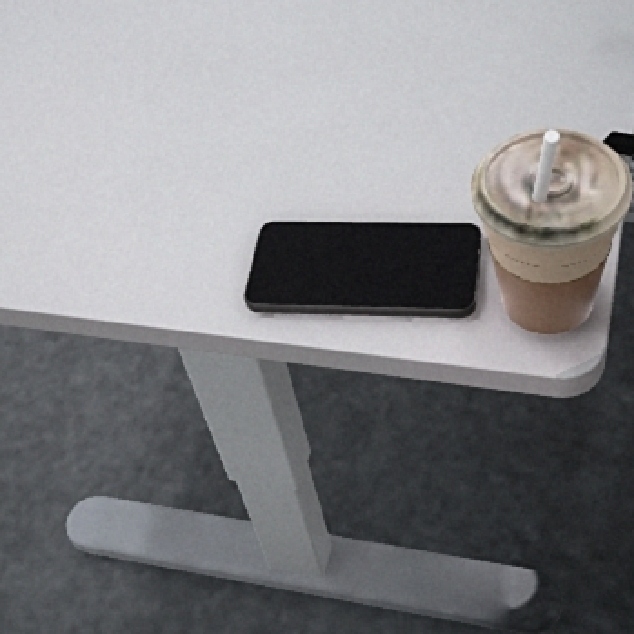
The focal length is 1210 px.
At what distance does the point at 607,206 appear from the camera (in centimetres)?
73.8

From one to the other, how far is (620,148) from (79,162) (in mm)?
443

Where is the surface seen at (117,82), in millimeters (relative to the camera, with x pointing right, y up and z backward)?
(-178, 209, -1069)

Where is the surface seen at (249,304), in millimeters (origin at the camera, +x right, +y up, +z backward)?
(-49, 9, -882)

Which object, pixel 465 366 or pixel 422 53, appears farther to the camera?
pixel 422 53

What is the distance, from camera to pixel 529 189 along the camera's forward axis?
75.6 cm

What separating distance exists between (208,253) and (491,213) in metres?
0.267

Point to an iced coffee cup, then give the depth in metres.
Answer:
[553, 286], 0.779 metres

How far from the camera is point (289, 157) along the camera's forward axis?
3.221 ft

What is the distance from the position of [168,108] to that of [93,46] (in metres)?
0.123

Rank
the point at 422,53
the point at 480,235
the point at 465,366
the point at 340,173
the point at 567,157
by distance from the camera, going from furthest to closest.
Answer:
the point at 422,53
the point at 340,173
the point at 480,235
the point at 465,366
the point at 567,157

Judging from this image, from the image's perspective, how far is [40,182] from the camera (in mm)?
1005

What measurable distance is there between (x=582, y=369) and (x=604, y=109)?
254mm

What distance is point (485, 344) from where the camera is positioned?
84.3 centimetres

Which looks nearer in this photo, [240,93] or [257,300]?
[257,300]

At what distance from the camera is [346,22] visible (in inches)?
42.34

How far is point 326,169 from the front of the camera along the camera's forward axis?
967 mm

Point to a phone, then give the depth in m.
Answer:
[389,269], 0.881 m

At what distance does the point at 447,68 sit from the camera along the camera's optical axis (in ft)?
3.347
